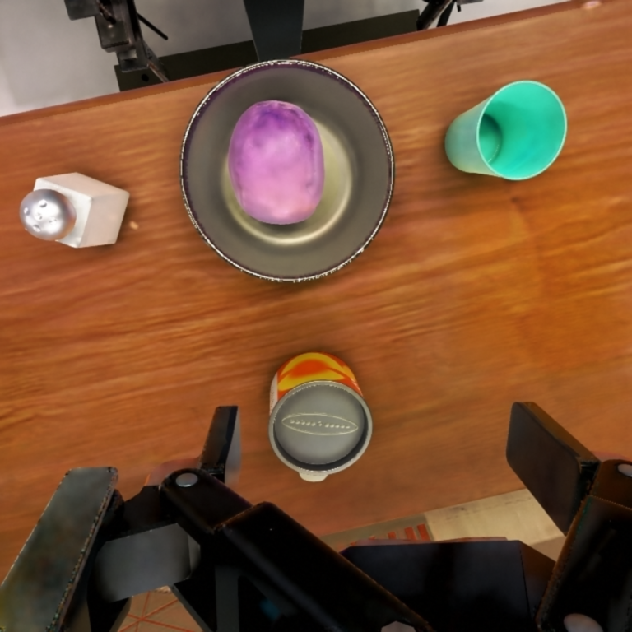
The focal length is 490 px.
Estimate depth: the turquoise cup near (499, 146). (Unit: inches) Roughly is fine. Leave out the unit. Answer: 13
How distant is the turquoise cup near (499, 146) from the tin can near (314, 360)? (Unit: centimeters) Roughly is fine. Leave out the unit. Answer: 19
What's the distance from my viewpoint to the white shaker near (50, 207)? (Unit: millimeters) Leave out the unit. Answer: 237
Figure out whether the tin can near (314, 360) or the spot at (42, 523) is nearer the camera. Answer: spot at (42, 523)
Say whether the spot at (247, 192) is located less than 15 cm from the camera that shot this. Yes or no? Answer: No
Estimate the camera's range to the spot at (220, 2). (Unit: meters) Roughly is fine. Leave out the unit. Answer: 0.95
